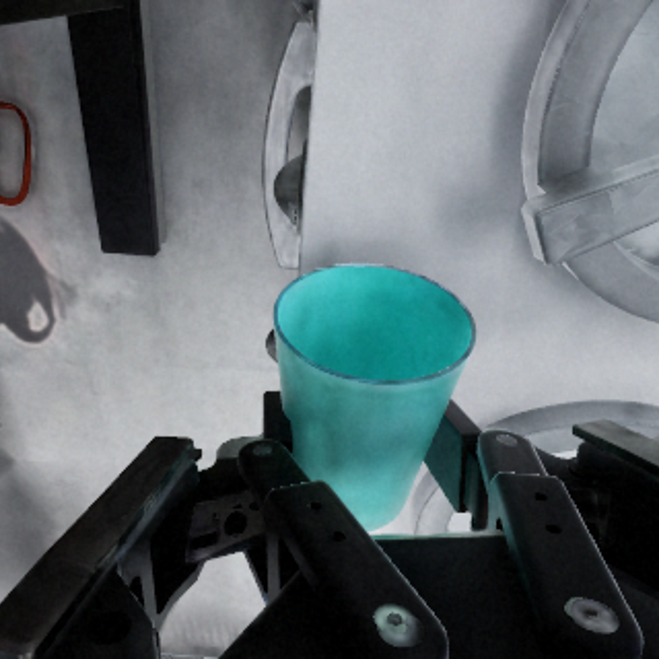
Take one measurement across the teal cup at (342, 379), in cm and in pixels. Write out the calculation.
Actual span ≈ 4.3 cm
Edge pixels: (276, 350), (438, 422)
Apparent span = √((438 - 276)² + (422 - 350)²) = 177 px
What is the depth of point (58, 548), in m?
0.09
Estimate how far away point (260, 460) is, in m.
0.12
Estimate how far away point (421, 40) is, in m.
0.14
